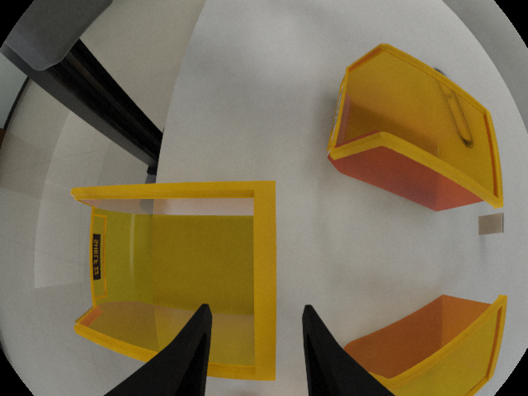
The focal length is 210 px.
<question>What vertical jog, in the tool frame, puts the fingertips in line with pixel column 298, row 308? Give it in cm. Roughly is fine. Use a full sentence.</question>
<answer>The TCP, moving up or down in gripper coordinates to center on pixel column 298, row 308, needs to go 13 cm down.</answer>
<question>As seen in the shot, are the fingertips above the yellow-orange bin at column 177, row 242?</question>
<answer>No.</answer>
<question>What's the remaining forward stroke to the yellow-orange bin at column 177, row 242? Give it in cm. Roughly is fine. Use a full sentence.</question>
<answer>The fingertips would draw even with the yellow-orange bin at column 177, row 242 after a forward move of 14 cm.</answer>
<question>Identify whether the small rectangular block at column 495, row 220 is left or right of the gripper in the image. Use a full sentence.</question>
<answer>In this image, the small rectangular block at column 495, row 220 sits on the gripper's right.</answer>
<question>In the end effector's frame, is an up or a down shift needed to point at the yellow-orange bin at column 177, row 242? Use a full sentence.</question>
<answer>In the gripper's own frame, the vertical direction toward the yellow-orange bin at column 177, row 242 is down.</answer>
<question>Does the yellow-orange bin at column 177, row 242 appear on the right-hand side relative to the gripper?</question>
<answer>no</answer>
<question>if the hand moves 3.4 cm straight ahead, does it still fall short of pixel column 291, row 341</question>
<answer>yes</answer>
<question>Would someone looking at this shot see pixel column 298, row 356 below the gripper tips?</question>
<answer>Yes.</answer>
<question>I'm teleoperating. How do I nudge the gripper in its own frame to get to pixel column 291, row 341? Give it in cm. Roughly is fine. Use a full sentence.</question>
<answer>Using the gripper's own axes, the move from the fingertips to pixel column 291, row 341 is 4 cm right, 17 cm down and 6 cm forward.</answer>
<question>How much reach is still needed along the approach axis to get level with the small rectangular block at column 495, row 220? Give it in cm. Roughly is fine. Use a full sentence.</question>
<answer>Looking down the gripper's axis, the fingertips are behind the small rectangular block at column 495, row 220 by 11 cm.</answer>
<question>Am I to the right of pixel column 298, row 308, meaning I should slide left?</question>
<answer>no</answer>
